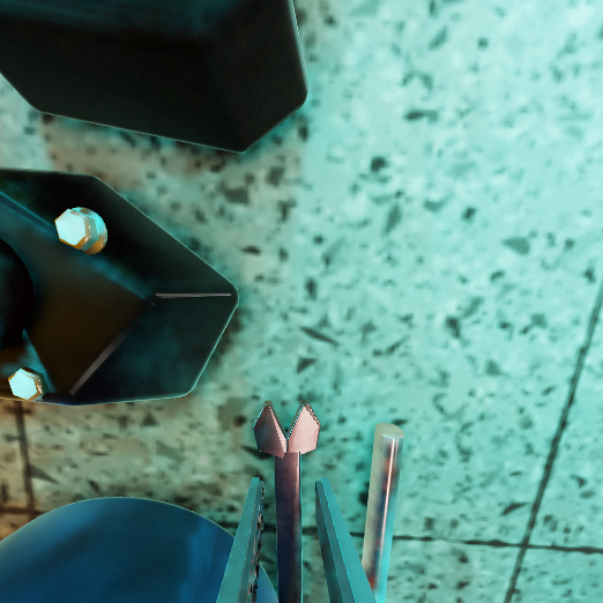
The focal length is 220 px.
(1) depth of the point at 546,596
Reply in plain English.
Solution: The estimated depth of the point at 546,596 from the camera is 137 mm.
(2) Is the axle located at 377,557 nearer the camera than the point at 236,92, or is it the reverse? Reply in plain English.
Solution: Checking the axle located at 377,557 against the point at 236,92, the one with less depth is the point at 236,92.
(3) Let me know the depth of the point at 350,601. Reply in plain English.
Solution: The estimated depth of the point at 350,601 from the camera is 50 mm.
(4) farther from camera: the point at 110,436 or the point at 103,69? Reply in plain English.
Solution: Between the point at 110,436 and the point at 103,69, the one lying at greater depth is the point at 110,436.
(5) Can you tell if the big spanner located at 263,426 is more than 200 mm away from the camera?
Solution: no
(6) What's the z-distance of the point at 358,95 from the camera? Reply in plain English.
Solution: In this image, the depth of the point at 358,95 is roughly 114 mm.
(7) How far away does the point at 318,412 sit from the point where this was shot? Reply in plain English.
Solution: By my estimate, the point at 318,412 is 118 mm from the camera.
